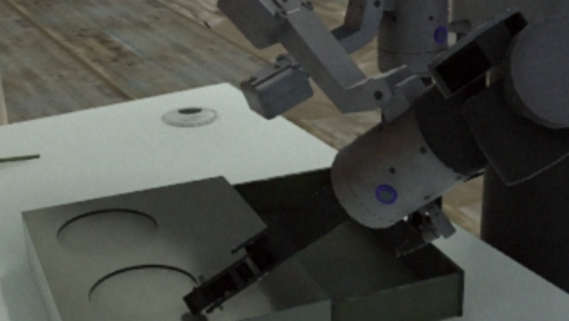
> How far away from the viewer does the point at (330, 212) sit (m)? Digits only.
0.638
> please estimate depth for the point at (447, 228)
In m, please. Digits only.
0.620
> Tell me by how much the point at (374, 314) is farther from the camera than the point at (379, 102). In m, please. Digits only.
0.152
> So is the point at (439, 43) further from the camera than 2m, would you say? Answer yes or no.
No
